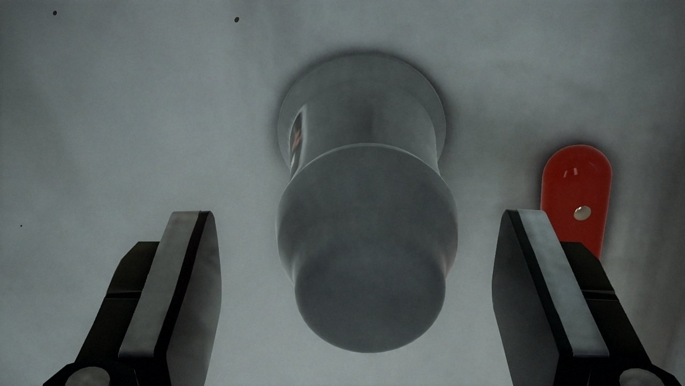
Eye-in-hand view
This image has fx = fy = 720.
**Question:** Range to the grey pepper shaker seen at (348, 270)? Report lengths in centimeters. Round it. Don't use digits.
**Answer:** Thirteen centimetres.

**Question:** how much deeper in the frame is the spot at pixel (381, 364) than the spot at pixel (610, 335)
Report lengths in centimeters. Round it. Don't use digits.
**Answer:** Fourteen centimetres.

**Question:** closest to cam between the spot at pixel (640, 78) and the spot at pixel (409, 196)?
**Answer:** The spot at pixel (409, 196).

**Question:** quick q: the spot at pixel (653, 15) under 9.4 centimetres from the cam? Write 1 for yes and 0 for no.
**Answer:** 0

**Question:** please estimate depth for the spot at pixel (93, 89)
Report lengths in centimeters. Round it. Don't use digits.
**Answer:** Nineteen centimetres.

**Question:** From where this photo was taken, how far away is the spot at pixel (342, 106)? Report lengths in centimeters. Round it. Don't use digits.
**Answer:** Sixteen centimetres.

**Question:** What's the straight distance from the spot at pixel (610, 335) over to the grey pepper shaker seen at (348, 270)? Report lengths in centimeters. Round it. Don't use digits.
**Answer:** Five centimetres.

